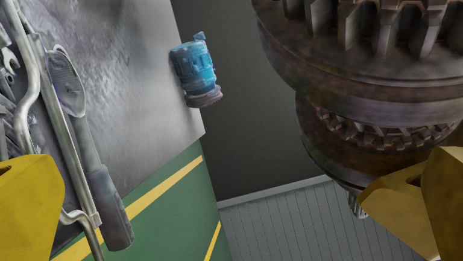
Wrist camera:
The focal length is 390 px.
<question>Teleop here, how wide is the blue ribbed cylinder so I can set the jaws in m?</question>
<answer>The blue ribbed cylinder: about 0.116m.</answer>
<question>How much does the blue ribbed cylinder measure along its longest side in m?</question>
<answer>around 0.214m</answer>
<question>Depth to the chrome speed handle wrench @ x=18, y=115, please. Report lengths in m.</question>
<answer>Close to 0.342m.</answer>
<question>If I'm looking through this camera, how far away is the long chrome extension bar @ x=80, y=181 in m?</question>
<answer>It's about 0.435m away.</answer>
